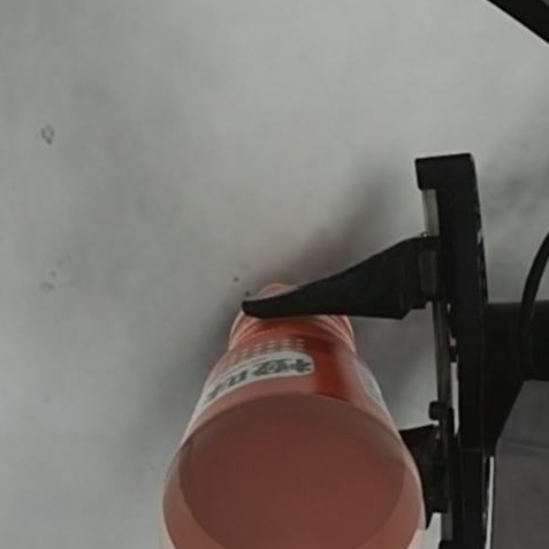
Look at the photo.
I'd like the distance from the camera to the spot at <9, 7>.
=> approximately 23.0 centimeters
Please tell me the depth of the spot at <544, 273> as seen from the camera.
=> approximately 28.2 centimeters
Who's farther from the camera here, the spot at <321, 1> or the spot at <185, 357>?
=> the spot at <185, 357>
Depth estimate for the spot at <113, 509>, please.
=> approximately 35.7 centimeters
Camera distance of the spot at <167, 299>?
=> approximately 29.1 centimeters
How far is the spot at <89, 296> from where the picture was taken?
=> approximately 29.1 centimeters
